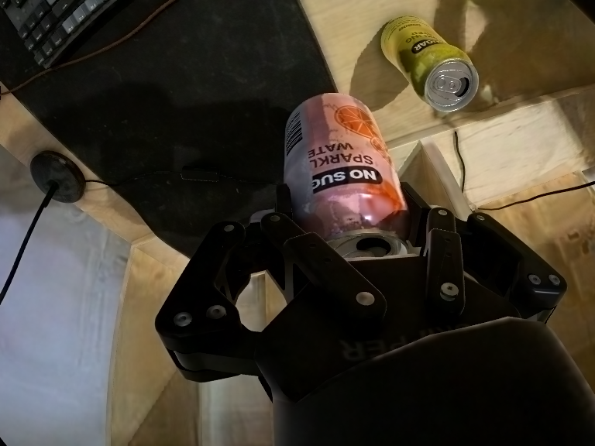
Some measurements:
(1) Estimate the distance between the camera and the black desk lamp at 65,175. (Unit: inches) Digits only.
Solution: 14.9
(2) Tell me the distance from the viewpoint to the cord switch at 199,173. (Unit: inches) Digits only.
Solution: 16.1
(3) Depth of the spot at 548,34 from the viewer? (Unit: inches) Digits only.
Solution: 9.3
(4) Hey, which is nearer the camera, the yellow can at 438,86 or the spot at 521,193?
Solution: yellow can at 438,86
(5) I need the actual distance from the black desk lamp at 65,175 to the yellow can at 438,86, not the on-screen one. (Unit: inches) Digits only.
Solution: 21.1
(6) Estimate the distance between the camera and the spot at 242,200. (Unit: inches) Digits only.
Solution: 18.2
